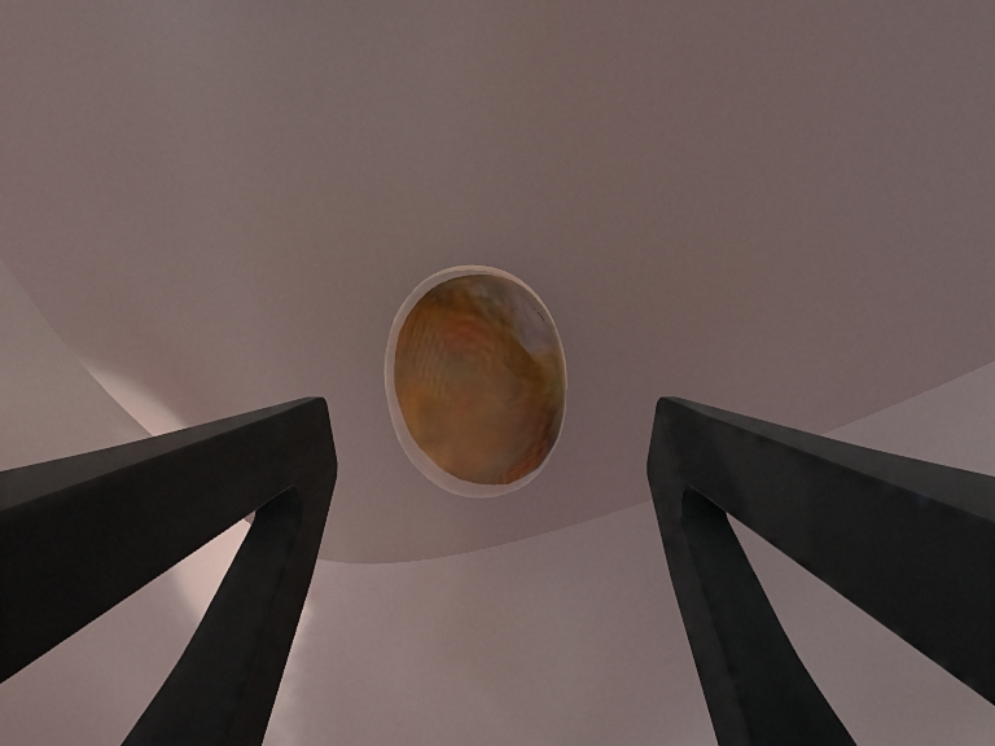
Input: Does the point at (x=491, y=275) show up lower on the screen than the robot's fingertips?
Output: No.
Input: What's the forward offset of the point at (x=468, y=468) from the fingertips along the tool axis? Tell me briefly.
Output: 5 mm.
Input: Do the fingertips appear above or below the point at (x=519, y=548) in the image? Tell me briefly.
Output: The fingertips appear above the point at (x=519, y=548) in the image.
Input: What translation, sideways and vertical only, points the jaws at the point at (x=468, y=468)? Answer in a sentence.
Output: Shift 4 mm left and 11 mm down.
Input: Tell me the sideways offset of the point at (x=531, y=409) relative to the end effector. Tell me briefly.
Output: 7 mm right to line up with the point at (x=531, y=409).
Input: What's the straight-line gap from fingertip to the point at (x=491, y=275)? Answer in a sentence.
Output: The fingertips are 26 mm from the point at (x=491, y=275).
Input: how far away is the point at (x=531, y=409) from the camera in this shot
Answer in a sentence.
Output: Its depth is about 84 mm.
